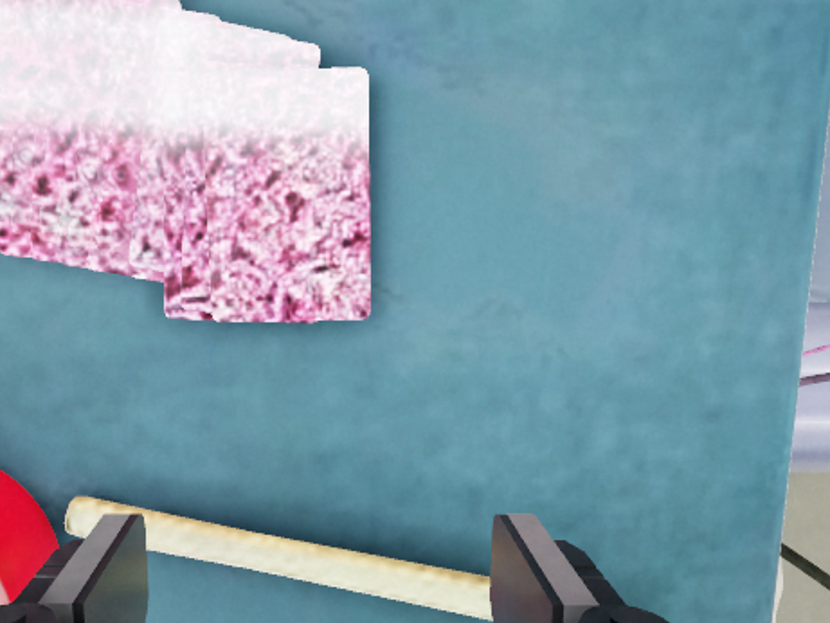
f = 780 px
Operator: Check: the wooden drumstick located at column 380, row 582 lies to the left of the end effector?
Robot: no
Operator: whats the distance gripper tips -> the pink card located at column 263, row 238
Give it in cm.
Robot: 15.0 centimetres
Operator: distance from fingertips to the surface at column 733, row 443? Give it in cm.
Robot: 21.8 centimetres
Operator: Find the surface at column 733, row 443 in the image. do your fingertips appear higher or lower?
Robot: lower
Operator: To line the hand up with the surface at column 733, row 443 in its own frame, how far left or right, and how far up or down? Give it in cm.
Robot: 15.8 centimetres right and 2.2 centimetres down
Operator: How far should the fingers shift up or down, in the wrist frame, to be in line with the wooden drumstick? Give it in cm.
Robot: 7.2 centimetres down
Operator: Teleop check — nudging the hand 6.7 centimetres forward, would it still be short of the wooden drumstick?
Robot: yes
